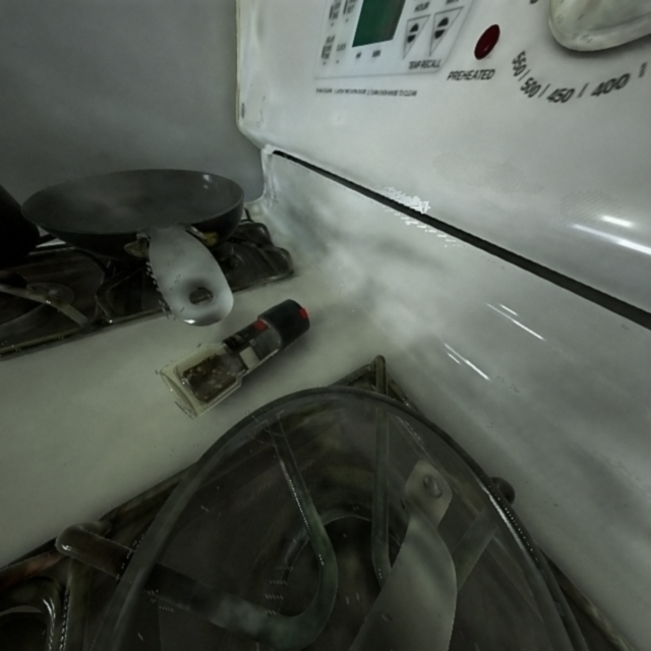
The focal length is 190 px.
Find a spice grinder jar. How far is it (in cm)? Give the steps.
Pixel: (220, 365)
Edge pixels: (209, 342), (238, 387)
Apparent span = √((238 − 209)² + (387 − 342)²) = 54 px
Actual span ≈ 4.1 cm
Depth = focal length × actual span / apparent span = 190 × 4.1 / 54 = 14.4 cm
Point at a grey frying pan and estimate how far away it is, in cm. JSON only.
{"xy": [108, 221], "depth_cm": 25.0}
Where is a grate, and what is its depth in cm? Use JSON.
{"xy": [35, 295], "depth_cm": 17.2}
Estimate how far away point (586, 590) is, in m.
0.107
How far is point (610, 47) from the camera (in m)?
0.068
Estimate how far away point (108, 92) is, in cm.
28.4
